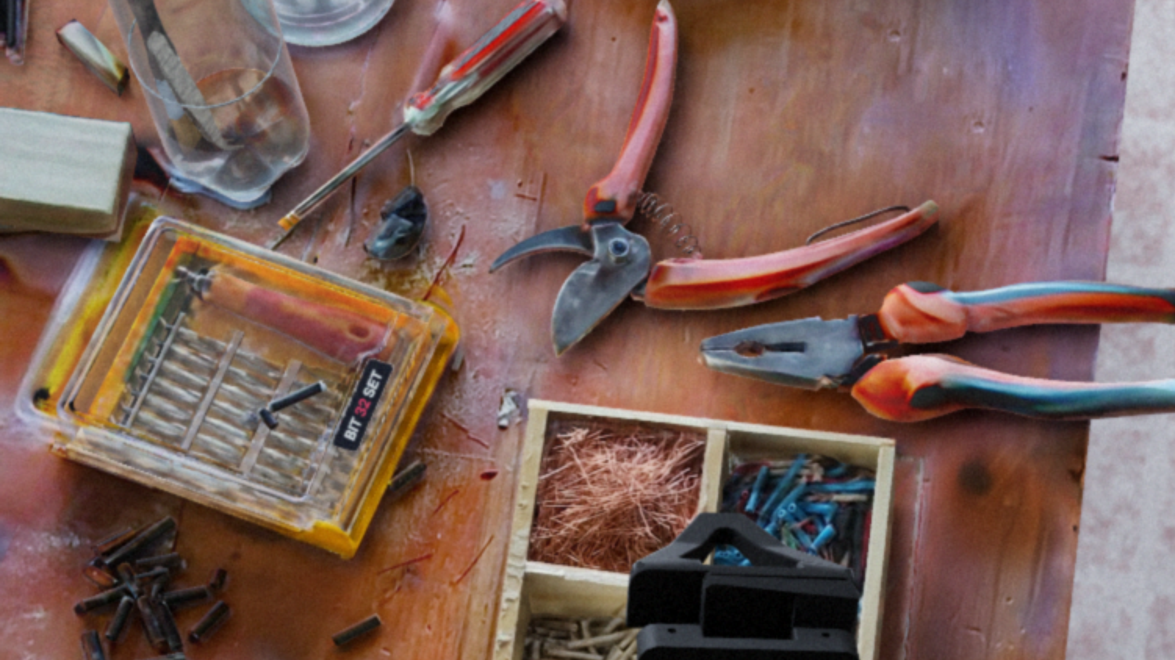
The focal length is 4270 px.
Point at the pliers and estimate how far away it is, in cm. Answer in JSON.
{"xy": [781, 358], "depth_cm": 161.6}
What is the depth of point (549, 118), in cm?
168.6
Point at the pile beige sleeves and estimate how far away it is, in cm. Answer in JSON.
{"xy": [614, 651], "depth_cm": 156.2}
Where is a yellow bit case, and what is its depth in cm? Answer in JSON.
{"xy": [294, 326], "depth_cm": 161.9}
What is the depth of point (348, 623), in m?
1.598
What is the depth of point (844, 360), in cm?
161.8
